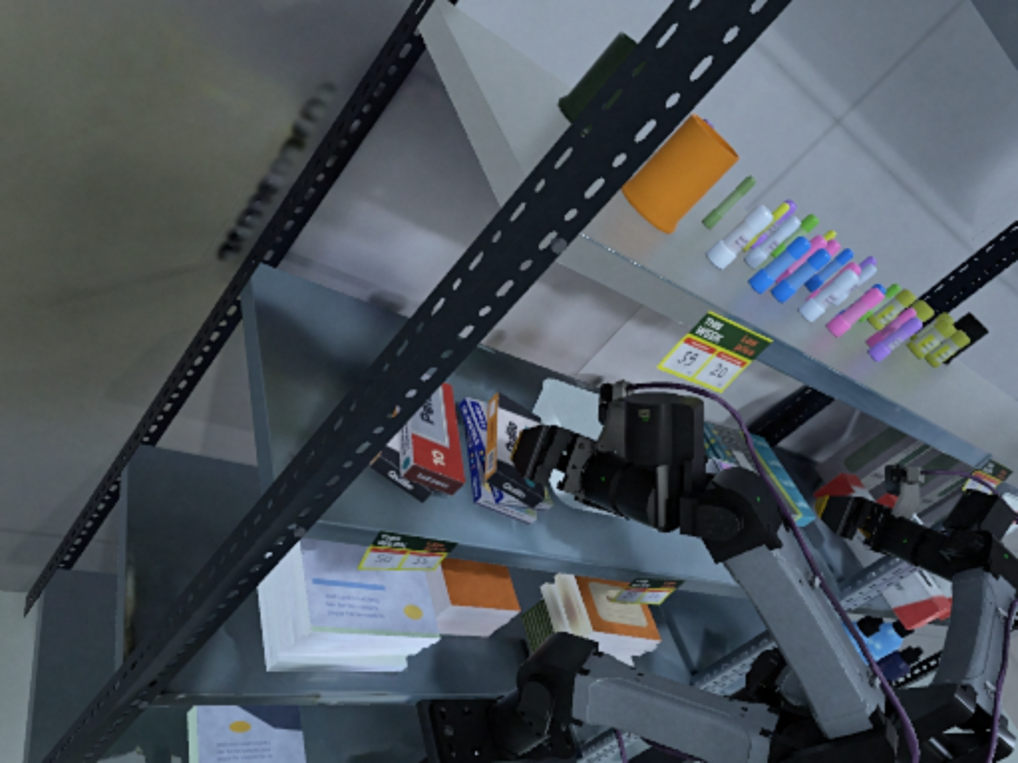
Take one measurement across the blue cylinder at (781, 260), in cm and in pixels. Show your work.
Physical span ≈ 7.0 cm
Edge pixels: (753, 288), (806, 238)
Span in the image = √((806 - 753)² + (288 - 238)²) = 73 px
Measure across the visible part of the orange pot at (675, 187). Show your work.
Physical span ≈ 11.1 cm
Edge pixels: (640, 216), (719, 134)
Span in the image = √((719 - 640)² + (216 - 134)²) = 114 px
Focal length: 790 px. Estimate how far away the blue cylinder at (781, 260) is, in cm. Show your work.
Distance = focal length × physical span / span in the image = 790 × 7.0 / 73 = 75.8 cm
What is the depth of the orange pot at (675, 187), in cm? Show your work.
Distance = focal length × physical span / span in the image = 790 × 11.1 / 114 = 76.9 cm
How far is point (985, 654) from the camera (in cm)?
88.6
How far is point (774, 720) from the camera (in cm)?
74.9
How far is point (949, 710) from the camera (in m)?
0.835
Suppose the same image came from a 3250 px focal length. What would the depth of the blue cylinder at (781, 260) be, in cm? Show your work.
Distance = focal length × physical span / span in the image = 3250 × 7.0 / 73 = 311.6 cm
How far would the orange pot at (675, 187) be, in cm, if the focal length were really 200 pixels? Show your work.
Distance = focal length × physical span / span in the image = 200 × 11.1 / 114 = 19.5 cm
